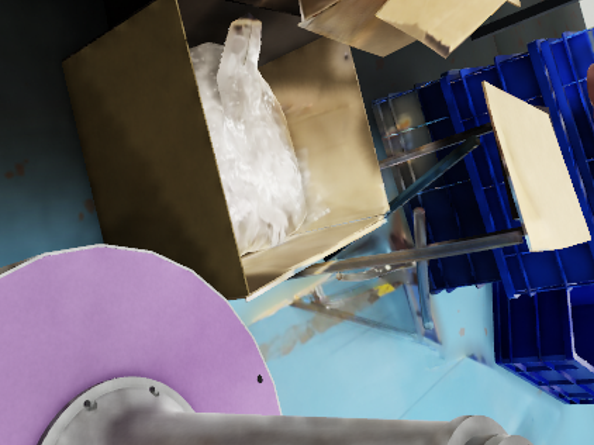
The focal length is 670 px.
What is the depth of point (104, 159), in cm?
113.6
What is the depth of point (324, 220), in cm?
140.3
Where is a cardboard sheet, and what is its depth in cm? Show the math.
Position in the image: (525, 124)
Edge pixels: (514, 97), (561, 247)
Span in pixels = sqrt((561 - 514)^2 + (247 - 97)^2) = 157 px
Real span ≈ 29.9 cm
Depth = focal length * real span / span in pixels = 670 * 29.9 / 157 = 127.6 cm
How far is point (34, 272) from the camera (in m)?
0.712
